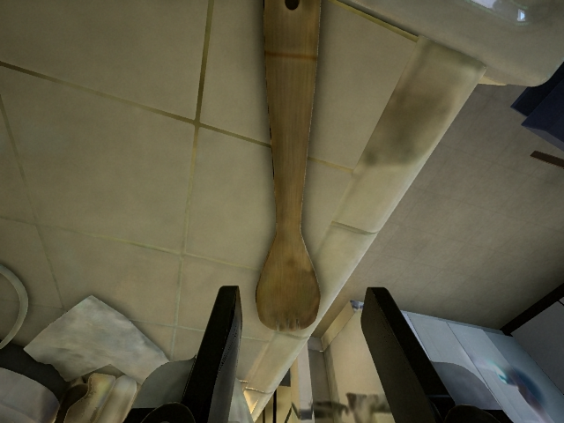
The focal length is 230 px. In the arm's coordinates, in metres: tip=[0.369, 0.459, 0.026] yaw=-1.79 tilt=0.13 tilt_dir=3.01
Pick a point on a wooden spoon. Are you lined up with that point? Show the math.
Wooden spoon: pixel (289, 61)
Where the gripper would land: (292, 199)
Gap right in the picture ≈ -0.003 m
Gap up in the picture ≈ 0.081 m
Picture right, in the arm's axes = (cos(yaw), sin(yaw)) = (cos(-1.79), sin(-1.79)) = (-0.217, -0.976)
Picture up, in the arm's axes = (-sin(yaw), cos(yaw)) = (0.976, -0.217)
Move = gap right · picture right + gap up · picture up = -0.003 · (-0.217, -0.976) + 0.081 · (0.976, -0.217) = (0.080, -0.015) m
Goal = tip + move = (0.369, 0.459) + (0.080, -0.015) = (0.449, 0.444) m
Length of the move = √(0.080² + (-0.015)²) = 0.081 m
Lined up (within 0.02 m)? 0.081 ≥ 0.02, so no
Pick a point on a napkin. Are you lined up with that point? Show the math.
Napkin: pixel (88, 323)
Where the gripper would land: (292, 199)
Gap right in the picture ≈ -0.202 m
Gap up in the picture ≈ -0.141 m
Picture right, in the arm's axes = (cos(yaw), sin(yaw)) = (cos(-1.79), sin(-1.79)) = (-0.217, -0.976)
Picture up, in the arm's axes = (-sin(yaw), cos(yaw)) = (0.976, -0.217)
Move = gap right · picture right + gap up · picture up = -0.202 · (-0.217, -0.976) + (-0.141) · (0.976, -0.217) = (-0.094, 0.228) m
Goal = tip + move = (0.369, 0.459) + (-0.094, 0.228) = (0.275, 0.687) m
Length of the move = √((-0.094)² + 0.228²) = 0.247 m
Lined up (within 0.02 m)? 0.247 ≥ 0.02, so no
